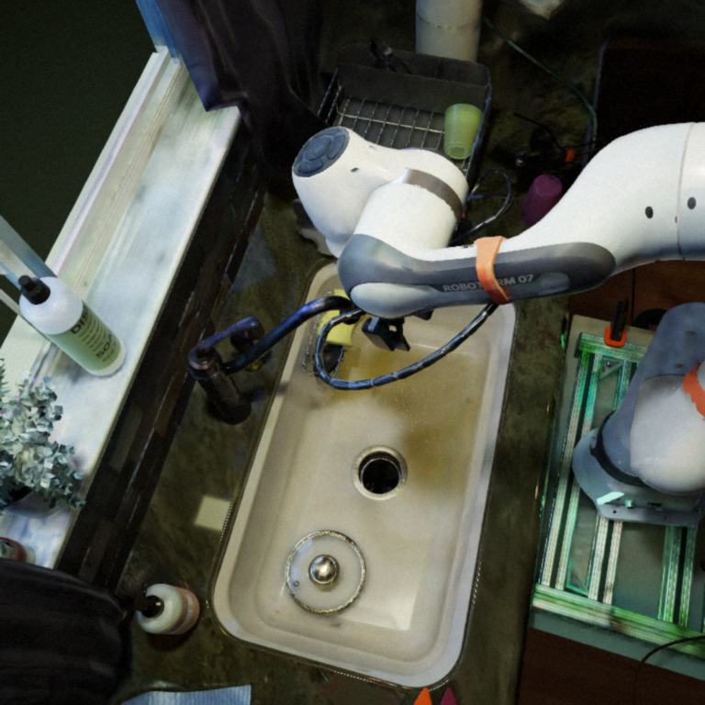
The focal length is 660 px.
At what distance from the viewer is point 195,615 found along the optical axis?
1010 millimetres

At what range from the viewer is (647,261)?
55.5 centimetres

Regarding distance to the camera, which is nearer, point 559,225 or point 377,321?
point 559,225

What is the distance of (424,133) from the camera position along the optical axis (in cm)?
137.7

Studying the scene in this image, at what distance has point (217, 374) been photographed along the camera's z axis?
0.995m

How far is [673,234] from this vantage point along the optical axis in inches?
20.37

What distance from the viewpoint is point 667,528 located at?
3.679 ft

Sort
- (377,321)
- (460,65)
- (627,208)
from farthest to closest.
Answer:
1. (460,65)
2. (377,321)
3. (627,208)

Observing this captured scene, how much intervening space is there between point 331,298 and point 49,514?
0.474 m

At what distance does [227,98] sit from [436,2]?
58.0 centimetres

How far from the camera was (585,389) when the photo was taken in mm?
1214

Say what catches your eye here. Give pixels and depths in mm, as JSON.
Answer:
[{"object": "hand soap pump bottle", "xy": [173, 623], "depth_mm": 930}, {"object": "faucet spout", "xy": [307, 309], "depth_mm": 959}, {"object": "glass pot lid", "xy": [322, 581], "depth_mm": 1219}, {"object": "dish soap bottle", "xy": [87, 341], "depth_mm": 838}, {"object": "potted plant", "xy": [27, 491], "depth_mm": 762}]

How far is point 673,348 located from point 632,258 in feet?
1.072

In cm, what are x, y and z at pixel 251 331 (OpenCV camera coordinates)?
(-16.7, -3.4, 109.1)

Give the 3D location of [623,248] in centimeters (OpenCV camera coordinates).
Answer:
(22.1, -8.5, 53.6)

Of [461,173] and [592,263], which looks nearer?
[592,263]

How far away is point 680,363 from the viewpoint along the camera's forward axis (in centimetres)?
80.1

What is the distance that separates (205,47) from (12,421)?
0.526 m
